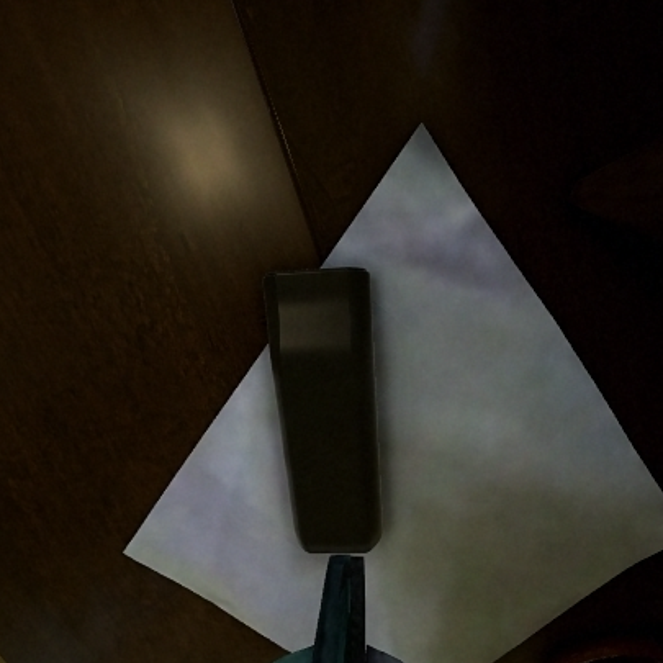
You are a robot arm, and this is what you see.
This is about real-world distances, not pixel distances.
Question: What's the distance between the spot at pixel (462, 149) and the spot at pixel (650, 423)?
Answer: 19.6 cm

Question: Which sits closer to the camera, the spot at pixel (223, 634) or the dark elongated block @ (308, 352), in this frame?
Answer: the dark elongated block @ (308, 352)

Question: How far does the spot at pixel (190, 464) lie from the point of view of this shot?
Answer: 18.2 cm

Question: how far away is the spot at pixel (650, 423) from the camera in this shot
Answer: 14.9 cm

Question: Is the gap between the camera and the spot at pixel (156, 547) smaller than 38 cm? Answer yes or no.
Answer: yes

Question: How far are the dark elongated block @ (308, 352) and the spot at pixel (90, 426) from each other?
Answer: 15.2 cm

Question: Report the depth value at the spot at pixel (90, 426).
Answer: 18.9 cm

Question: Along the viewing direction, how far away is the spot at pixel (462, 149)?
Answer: 14.7 cm

